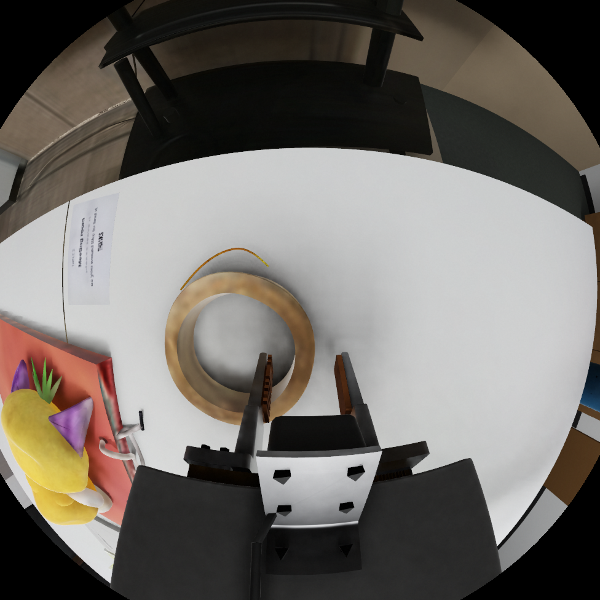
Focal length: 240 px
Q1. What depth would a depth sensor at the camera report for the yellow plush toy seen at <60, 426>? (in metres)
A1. The depth is 0.109 m.

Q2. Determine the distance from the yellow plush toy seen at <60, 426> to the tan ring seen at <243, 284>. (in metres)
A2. About 0.222 m apart.

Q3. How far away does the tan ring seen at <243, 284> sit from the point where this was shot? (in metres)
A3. The depth is 0.134 m.

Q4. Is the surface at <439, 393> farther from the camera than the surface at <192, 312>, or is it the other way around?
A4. The surface at <439, 393> is further.

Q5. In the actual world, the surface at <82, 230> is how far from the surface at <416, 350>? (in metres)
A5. Close to 0.323 m.

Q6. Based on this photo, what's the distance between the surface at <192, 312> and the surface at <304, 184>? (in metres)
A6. I'd say 0.119 m.

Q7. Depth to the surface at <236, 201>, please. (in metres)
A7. 0.156 m.

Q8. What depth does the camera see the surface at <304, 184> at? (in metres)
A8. 0.157 m, roughly.

